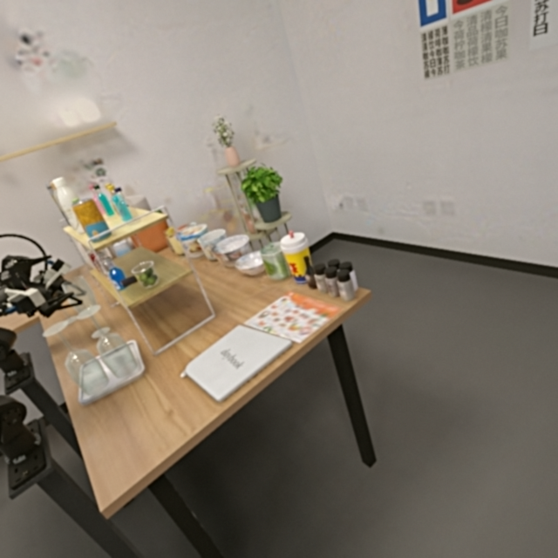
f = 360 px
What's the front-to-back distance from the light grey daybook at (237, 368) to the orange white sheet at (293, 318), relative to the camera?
about 5.2 inches
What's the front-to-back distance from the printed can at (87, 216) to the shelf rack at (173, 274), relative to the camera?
about 6.8 inches
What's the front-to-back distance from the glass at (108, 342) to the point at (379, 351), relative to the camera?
about 37.0 inches
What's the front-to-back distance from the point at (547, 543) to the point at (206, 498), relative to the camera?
about 16.4 inches
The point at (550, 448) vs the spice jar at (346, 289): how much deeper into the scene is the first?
about 10.6 inches
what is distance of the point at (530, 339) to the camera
about 65.1 inches
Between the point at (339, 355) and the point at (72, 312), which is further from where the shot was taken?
the point at (72, 312)
